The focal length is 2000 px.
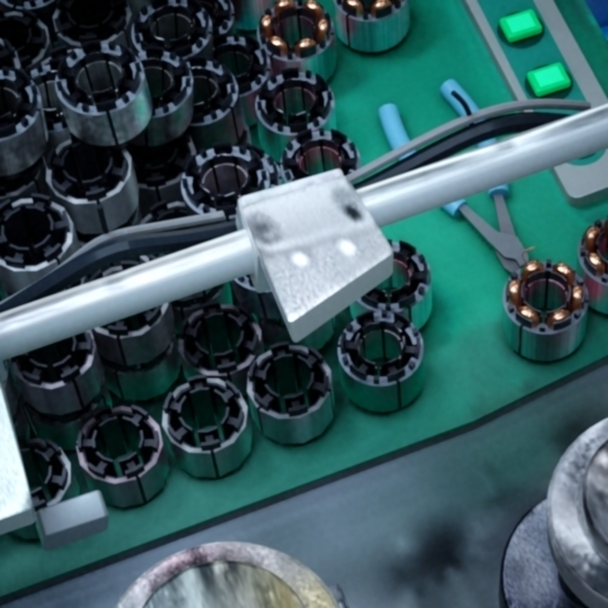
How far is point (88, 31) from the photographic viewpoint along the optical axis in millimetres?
930

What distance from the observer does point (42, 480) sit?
34.65 inches

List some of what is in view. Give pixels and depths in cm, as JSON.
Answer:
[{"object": "green button", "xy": [522, 23], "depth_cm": 97.7}]

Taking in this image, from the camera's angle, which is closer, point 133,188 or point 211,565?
point 211,565

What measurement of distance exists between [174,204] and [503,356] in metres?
0.162

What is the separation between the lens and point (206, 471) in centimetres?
86.6

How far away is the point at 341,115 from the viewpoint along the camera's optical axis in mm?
974

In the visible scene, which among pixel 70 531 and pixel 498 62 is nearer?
pixel 70 531

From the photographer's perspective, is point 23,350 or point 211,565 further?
point 23,350

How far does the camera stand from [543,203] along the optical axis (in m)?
0.939

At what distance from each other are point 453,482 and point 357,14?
0.785 feet

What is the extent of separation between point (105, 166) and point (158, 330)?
0.076 m

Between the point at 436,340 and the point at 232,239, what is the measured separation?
0.167 metres

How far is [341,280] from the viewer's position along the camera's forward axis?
0.741 metres

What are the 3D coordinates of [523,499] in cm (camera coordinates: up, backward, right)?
(-8.5, -87.3, 9.6)

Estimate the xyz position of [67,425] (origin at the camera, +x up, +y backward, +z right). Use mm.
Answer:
(-52, -862, -102)

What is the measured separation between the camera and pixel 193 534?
875 millimetres

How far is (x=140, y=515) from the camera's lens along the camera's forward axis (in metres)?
0.868
